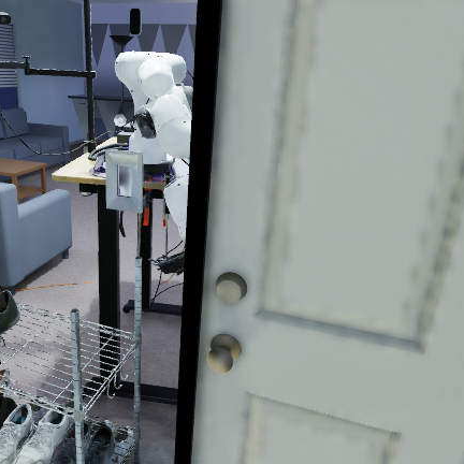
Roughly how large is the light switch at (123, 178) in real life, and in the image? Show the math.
Real size ~ 12.3 cm
Edges: (123, 210), (124, 150)
Apparent size = sqrt((124 - 123)**2 + (210 - 150)**2) = 60 px
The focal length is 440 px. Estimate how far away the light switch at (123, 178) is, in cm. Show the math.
Distance = focal length * real size / apparent size = 440 * 12.3 / 60 = 90.2 cm
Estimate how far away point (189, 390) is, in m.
0.918
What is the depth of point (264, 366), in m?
0.887
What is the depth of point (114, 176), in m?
0.890
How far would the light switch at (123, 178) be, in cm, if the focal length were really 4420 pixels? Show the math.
Distance = focal length * real size / apparent size = 4420 * 12.3 / 60 = 906.1 cm
